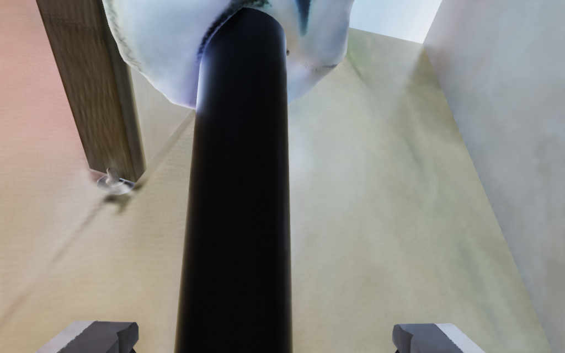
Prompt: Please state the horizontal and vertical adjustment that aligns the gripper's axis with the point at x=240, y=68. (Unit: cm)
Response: left by 0.9cm and up by 7.9cm

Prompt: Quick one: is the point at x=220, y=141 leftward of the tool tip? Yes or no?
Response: yes

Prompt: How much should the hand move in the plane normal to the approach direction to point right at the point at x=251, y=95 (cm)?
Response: left by 0.5cm and up by 7.0cm

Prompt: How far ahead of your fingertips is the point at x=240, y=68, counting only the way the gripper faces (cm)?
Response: 2.2cm

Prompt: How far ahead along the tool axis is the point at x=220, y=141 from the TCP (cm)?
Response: 1.3cm

